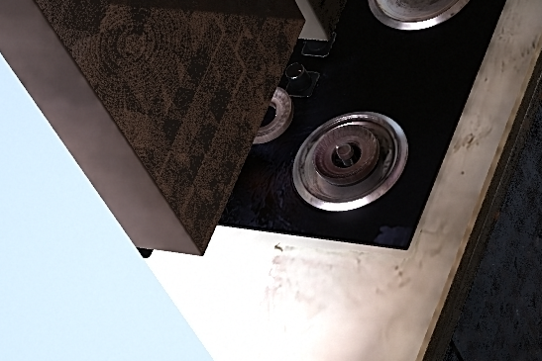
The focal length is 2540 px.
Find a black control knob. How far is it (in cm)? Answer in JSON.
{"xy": [303, 82], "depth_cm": 462.8}
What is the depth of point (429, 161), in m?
4.44
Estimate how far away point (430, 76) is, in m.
4.55
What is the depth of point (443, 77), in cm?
453.9
